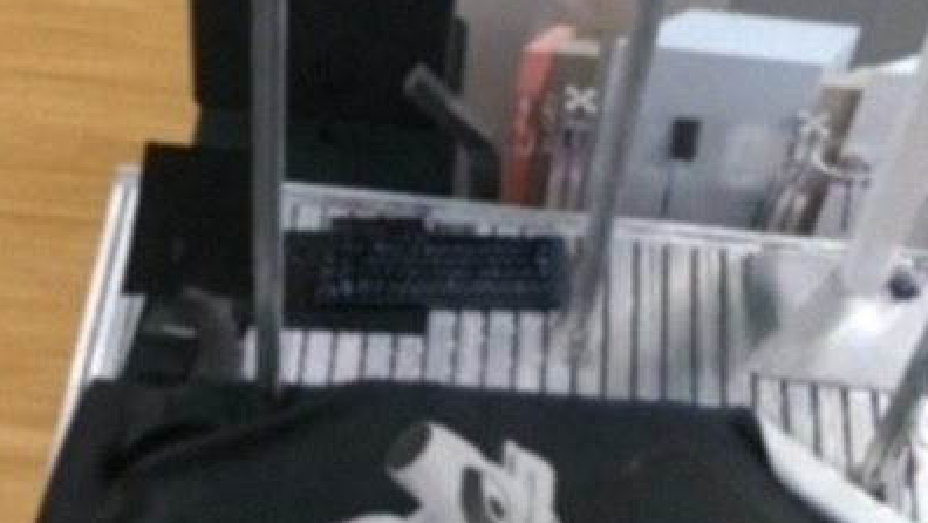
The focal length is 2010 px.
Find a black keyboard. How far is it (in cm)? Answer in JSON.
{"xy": [535, 261], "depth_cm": 276.1}
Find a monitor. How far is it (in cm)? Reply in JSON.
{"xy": [176, 247], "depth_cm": 257.1}
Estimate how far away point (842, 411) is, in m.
2.648
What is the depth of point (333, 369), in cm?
267.3
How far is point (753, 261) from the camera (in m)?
2.781
